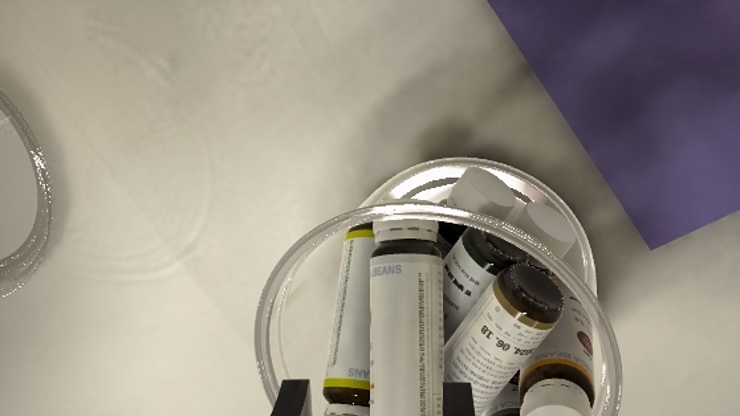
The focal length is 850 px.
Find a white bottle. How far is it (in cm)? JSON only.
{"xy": [410, 406], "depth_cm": 26.4}
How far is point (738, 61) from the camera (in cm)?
27.1
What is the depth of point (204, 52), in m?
0.32
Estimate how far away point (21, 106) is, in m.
0.34
